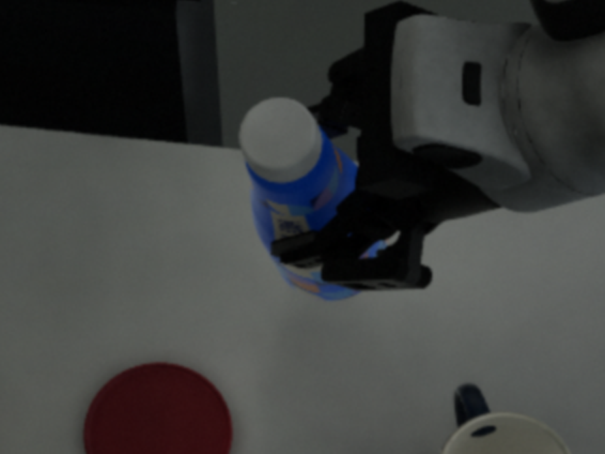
Please report how much more distance separates the camera from point (179, 87) than from point (256, 151). Round it. -> Approximately 0.5 m.
Guess how far point (250, 145) is from the lens. Round it. -> Estimated at 1.2 m.
Compute the depth of the red round coaster near (139, 417) in camera coordinates. Round it. -> It's about 1.5 m away.
Is the distance from the camera to point (211, 25) greater than the distance to point (126, 411)? Return a boolean. -> true
How far do you reckon point (250, 145) is from the red round coaster near (139, 417)? Round it. -> Roughly 0.3 m.
Camera distance of point (380, 276)? Round it. -> Around 1.2 m.
Does the gap between the lens and point (168, 423) exceed 3.4 m? Return a boolean. -> false
